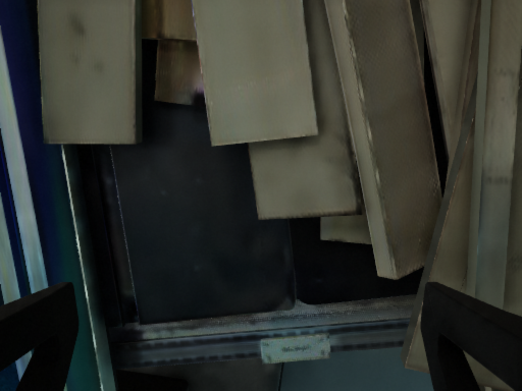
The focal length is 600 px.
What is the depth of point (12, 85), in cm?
35.3
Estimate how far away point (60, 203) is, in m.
0.40
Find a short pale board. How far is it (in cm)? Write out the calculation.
Location: (254, 80)
Edge pixels: (201, 74), (309, 61)
Size in the image = sqrt((309 - 201)^2 + (74 - 61)^2) = 109 px
Actual size: about 6.2 cm
Distance = focal length * actual size / size in the image = 600 * 6.2 / 109 = 34.1 cm
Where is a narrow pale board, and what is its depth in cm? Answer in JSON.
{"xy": [378, 100], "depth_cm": 34.7}
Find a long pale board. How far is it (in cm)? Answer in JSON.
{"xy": [450, 46], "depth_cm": 34.3}
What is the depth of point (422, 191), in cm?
37.1
